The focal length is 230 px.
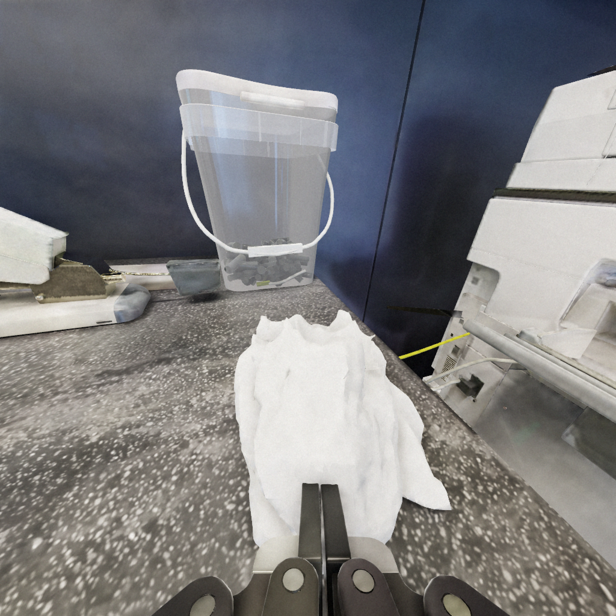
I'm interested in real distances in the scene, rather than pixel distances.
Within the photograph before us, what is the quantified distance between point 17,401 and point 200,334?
140 mm

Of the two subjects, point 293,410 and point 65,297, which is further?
point 65,297

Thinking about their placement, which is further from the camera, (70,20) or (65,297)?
(70,20)

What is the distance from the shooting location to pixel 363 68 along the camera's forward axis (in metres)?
0.47

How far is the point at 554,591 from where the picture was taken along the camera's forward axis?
0.11m

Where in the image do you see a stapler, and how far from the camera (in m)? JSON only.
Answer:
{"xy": [71, 301], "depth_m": 0.270}

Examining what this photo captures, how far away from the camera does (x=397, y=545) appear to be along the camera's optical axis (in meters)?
0.12

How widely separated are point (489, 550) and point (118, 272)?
0.40 m

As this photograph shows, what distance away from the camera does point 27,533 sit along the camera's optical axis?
0.11m

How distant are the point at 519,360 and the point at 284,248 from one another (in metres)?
0.28

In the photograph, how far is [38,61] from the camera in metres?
0.34

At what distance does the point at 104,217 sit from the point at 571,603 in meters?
0.68

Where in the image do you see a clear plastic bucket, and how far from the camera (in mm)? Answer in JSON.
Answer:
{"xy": [229, 138], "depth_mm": 249}

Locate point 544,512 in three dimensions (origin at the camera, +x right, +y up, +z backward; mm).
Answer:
(135, -117, -131)

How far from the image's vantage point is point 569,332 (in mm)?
305

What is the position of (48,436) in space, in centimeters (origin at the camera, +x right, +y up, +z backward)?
(-17.7, -8.7, -15.7)

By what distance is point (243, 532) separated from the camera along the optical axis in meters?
0.12

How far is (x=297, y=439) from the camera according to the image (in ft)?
0.32

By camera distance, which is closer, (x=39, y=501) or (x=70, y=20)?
(x=39, y=501)
